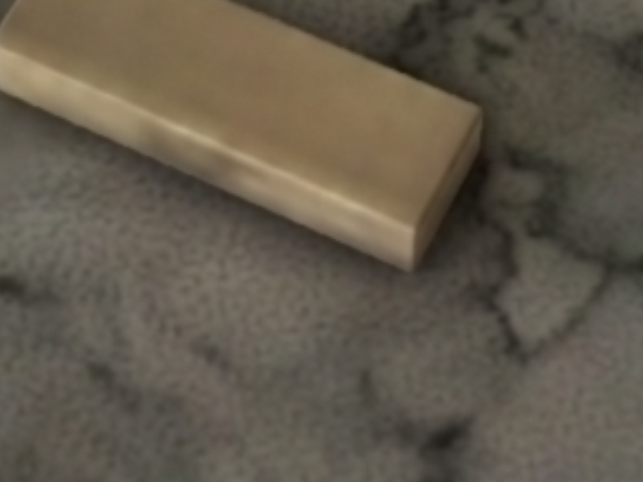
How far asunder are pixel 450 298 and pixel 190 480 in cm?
5.0

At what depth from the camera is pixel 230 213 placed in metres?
0.404

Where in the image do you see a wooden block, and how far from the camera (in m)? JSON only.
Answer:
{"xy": [109, 20], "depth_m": 0.402}

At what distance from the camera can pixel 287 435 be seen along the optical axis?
387 millimetres

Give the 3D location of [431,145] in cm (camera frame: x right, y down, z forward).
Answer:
(1.7, -1.5, 39.2)

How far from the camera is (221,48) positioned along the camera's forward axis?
1.312ft

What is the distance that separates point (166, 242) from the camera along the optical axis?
1.318ft

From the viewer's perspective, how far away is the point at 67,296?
1.304ft

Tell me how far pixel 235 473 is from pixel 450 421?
3.4 cm

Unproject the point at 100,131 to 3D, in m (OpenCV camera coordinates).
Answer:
(-0.036, -0.018, 0.408)

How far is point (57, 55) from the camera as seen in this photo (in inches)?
15.72

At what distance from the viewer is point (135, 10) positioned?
40.3cm

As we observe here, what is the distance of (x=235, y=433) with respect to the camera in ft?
1.270

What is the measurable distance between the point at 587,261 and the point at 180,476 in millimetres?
73
